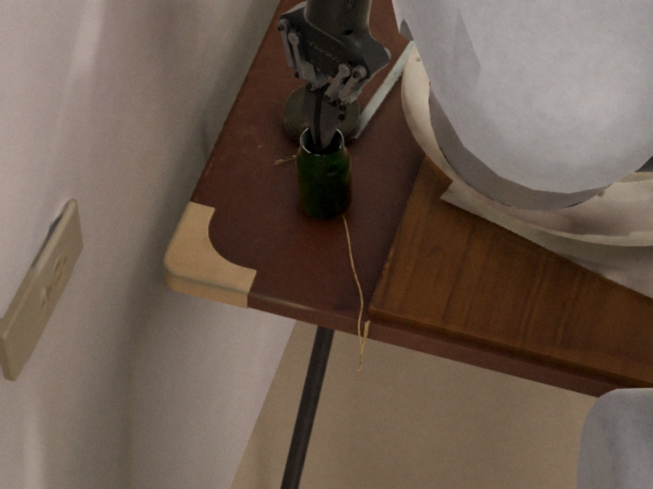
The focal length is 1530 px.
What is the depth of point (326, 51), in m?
1.19
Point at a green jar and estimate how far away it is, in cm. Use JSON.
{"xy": [326, 195], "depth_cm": 129.0}
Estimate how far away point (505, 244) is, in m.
1.30
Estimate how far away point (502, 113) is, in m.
0.60
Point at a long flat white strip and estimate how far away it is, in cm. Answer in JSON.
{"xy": [377, 96], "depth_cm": 141.6}
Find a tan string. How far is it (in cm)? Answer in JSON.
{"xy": [367, 323], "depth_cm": 125.2}
